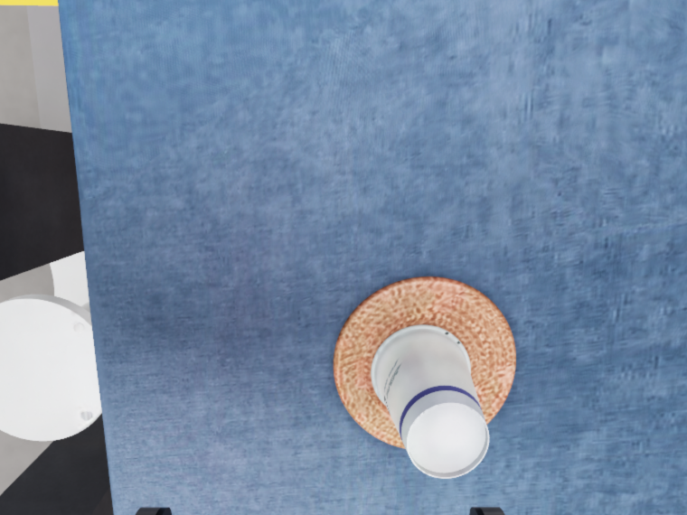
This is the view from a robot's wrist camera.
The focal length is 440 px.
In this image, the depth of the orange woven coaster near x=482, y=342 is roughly 378 mm.
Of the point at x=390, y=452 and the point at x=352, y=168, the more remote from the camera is the point at x=390, y=452.
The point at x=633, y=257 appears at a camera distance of 374 mm.
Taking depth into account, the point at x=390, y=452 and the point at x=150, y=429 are 215 mm apart.
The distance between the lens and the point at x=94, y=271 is 356 mm.
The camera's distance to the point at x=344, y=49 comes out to 329 mm.
